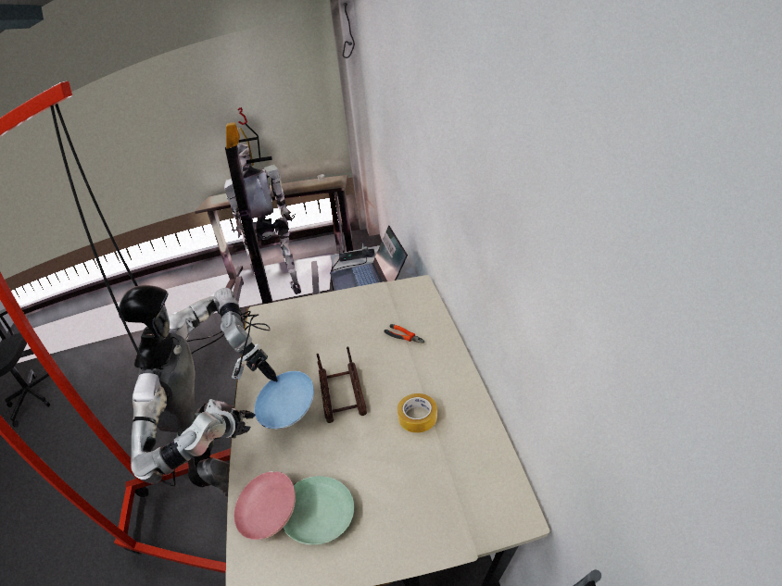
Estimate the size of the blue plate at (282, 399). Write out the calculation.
True size ≈ 19.3 cm
Edge pixels: (260, 424), (308, 376)
Size in pixels = √((308 - 260)² + (424 - 376)²) = 68 px
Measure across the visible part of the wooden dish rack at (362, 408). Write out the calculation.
True size ≈ 11.3 cm
Edge pixels: (320, 389), (359, 380)
Size in pixels = √((359 - 320)² + (389 - 380)²) = 40 px
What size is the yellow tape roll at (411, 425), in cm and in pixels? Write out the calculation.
True size ≈ 11.0 cm
Edge pixels: (397, 413), (437, 413)
Size in pixels = 437 - 397 = 40 px
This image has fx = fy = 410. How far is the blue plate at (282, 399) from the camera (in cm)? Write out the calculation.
Depth = focal length · true size / size in pixels = 410 · 19.3 / 68 = 116.4 cm
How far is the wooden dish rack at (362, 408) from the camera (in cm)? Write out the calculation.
Depth = focal length · true size / size in pixels = 410 · 11.3 / 40 = 115.8 cm
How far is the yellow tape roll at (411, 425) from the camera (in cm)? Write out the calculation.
Depth = focal length · true size / size in pixels = 410 · 11.0 / 40 = 112.8 cm
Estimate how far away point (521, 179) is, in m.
0.727
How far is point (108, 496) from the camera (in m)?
1.799
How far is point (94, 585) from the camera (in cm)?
139.3
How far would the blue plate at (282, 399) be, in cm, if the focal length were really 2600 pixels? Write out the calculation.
Depth = focal length · true size / size in pixels = 2600 · 19.3 / 68 = 737.9 cm
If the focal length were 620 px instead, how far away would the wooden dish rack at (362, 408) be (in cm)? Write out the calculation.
Depth = focal length · true size / size in pixels = 620 · 11.3 / 40 = 175.2 cm
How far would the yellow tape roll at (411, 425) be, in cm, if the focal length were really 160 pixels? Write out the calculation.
Depth = focal length · true size / size in pixels = 160 · 11.0 / 40 = 44.0 cm
